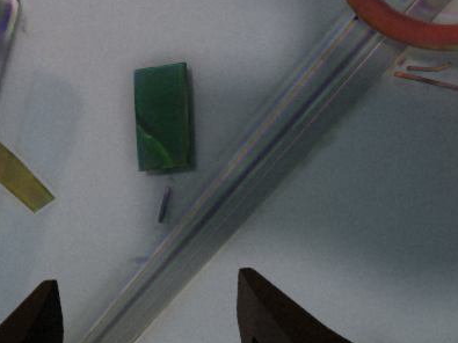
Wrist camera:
Can I get the width of the small green rectangular block at (164,80)?
2.1 centimeters
Say the depth of the small green rectangular block at (164,80).
19.9 centimeters
